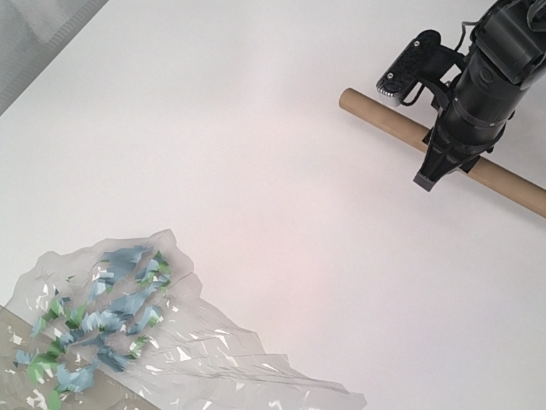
Q1. What distance is pixel (434, 163) from the camera at?
A1. Roughly 741 mm

Q2. i need the depth for pixel (261, 265)
A2. Roughly 854 mm

Q3. What is the depth value of pixel (205, 173)?
A3. Roughly 926 mm

Q4. What distance separates pixel (205, 173) from pixel (167, 40)?
A4. Roughly 224 mm

